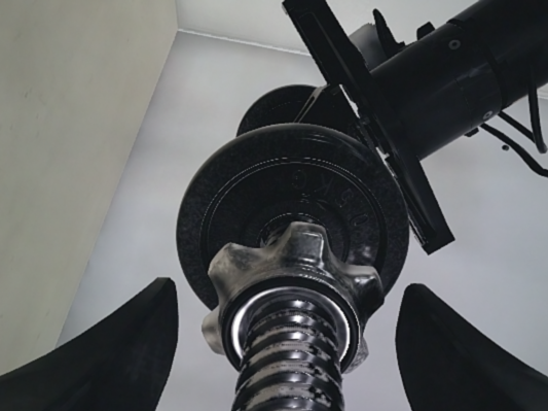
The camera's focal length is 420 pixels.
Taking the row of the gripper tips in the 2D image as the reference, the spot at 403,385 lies below it.
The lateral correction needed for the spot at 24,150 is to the left.
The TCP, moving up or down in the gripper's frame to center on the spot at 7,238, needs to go 10.6 cm down.
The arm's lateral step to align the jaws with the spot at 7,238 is 28.5 cm left.
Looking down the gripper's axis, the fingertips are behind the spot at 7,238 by 27.0 cm.
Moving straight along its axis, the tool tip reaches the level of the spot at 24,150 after 30.6 cm.
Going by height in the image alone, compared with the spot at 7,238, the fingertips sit lower.
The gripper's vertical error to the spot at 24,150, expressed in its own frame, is 2.6 cm down.
